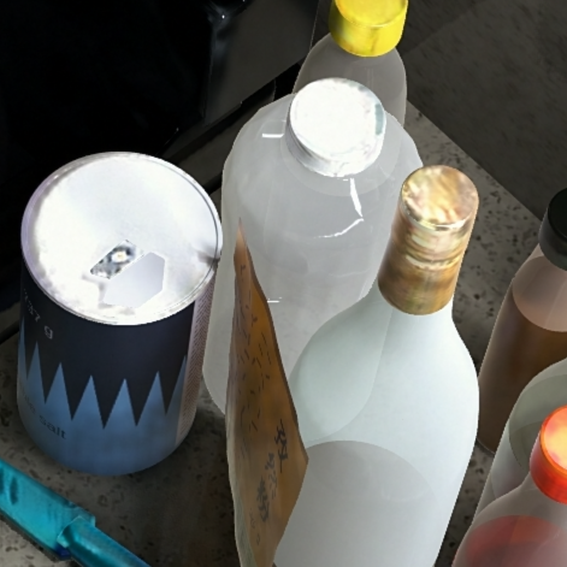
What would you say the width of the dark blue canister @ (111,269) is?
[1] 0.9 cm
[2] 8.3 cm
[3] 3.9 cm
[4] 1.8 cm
[2]
